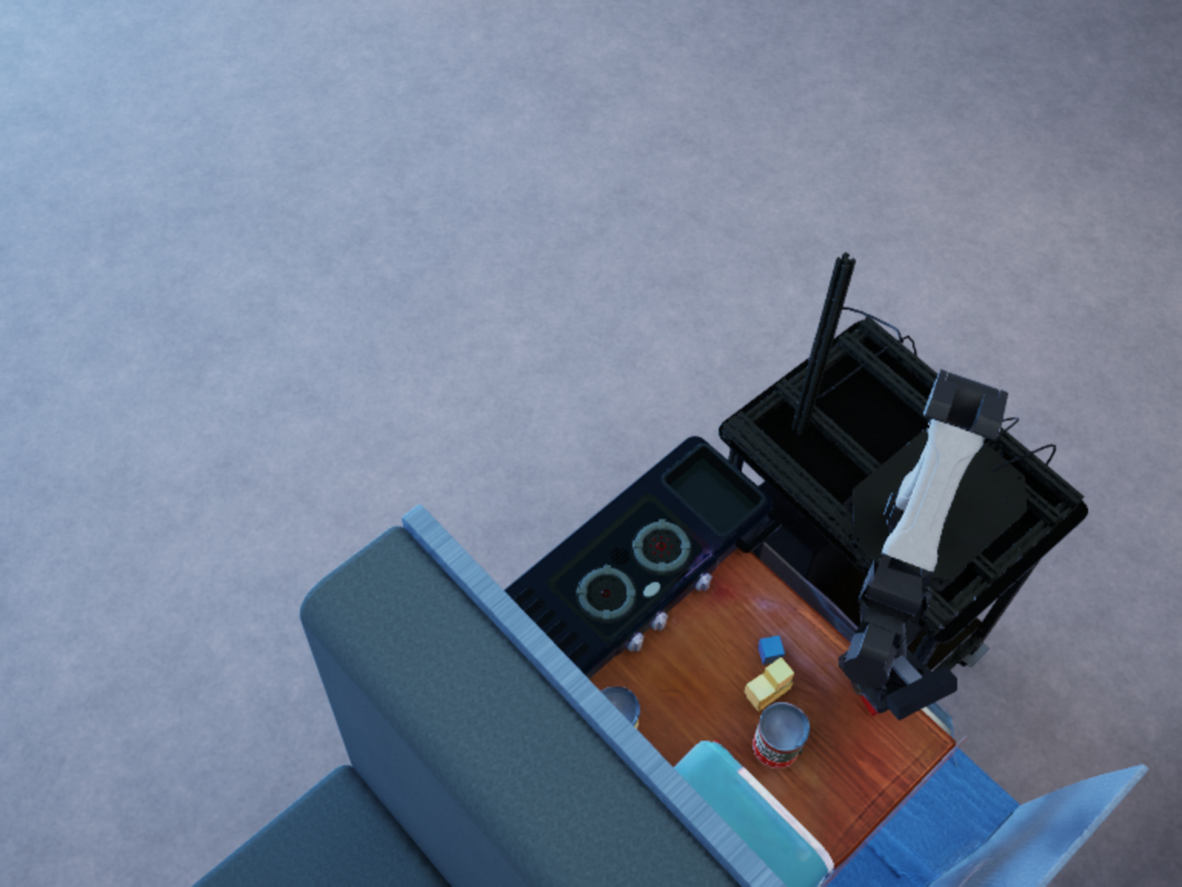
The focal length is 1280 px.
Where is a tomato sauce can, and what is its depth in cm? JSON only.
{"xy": [785, 724], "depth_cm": 173.1}
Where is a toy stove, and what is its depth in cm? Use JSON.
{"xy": [648, 541], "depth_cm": 190.7}
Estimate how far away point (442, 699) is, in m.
1.51
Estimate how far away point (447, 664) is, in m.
1.53
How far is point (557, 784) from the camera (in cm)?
145.6
